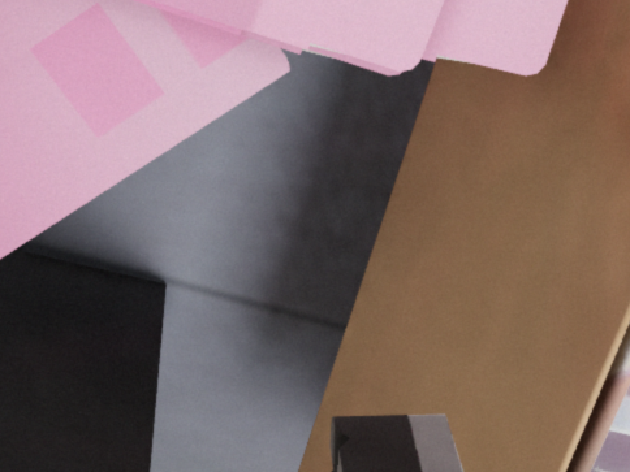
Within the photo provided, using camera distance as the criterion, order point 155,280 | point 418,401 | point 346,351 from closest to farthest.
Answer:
point 418,401
point 346,351
point 155,280

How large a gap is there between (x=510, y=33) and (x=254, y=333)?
16.37 inches

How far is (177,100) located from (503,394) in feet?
0.600

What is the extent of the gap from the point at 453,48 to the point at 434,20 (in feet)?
0.070

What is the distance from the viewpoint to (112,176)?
0.598 meters

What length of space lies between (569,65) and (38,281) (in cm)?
40.3

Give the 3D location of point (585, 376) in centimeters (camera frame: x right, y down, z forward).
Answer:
(10.4, 5.4, 57.1)

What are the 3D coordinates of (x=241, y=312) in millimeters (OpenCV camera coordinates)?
(-47, 49, 932)

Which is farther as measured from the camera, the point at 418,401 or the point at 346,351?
the point at 346,351

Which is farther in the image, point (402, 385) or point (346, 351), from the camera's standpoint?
point (346, 351)

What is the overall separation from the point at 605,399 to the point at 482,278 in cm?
8.1

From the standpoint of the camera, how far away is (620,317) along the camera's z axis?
0.557 meters

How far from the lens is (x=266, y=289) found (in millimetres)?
926

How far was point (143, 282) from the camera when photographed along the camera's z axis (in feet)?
2.989

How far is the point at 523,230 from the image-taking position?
1.999 ft

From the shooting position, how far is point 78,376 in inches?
30.95

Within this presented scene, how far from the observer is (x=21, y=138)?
23.18 inches

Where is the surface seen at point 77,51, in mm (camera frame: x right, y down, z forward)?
(-95, -74, 575)

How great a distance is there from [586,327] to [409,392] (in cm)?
12.7

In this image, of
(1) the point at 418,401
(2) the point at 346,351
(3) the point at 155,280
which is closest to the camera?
(1) the point at 418,401

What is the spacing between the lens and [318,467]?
2.454 feet

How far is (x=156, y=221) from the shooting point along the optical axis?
2.962 ft
